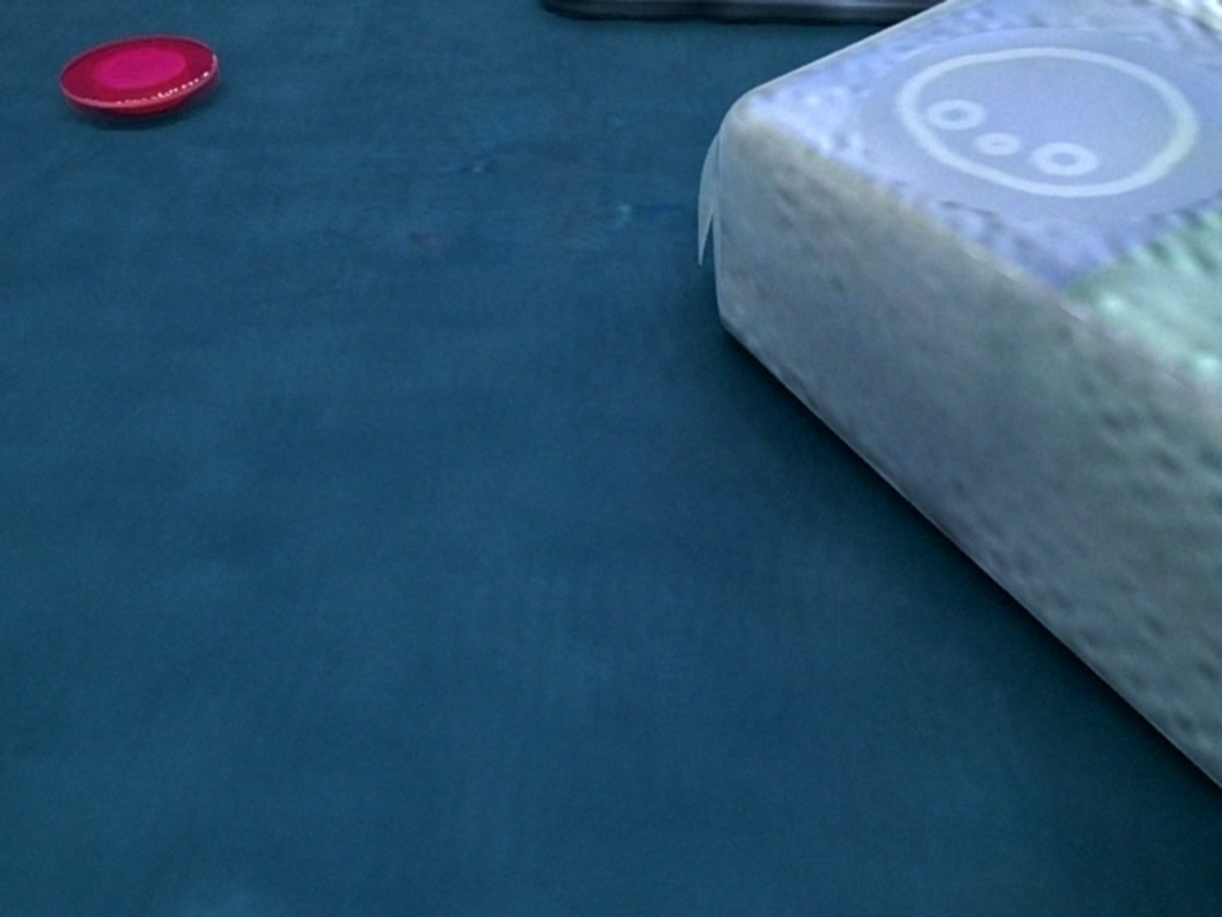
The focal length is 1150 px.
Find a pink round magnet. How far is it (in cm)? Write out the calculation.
Pixel: (143, 70)
Endpoints: (63, 91), (217, 66)
Size in the image = sqrt((217 - 63)^2 + (91 - 66)^2) = 156 px
Real size ≈ 2.9 cm
Depth = focal length * real size / size in the image = 1150 * 2.9 / 156 = 21.4 cm
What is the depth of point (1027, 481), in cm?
12.4
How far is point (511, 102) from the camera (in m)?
0.23
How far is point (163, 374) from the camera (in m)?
0.17
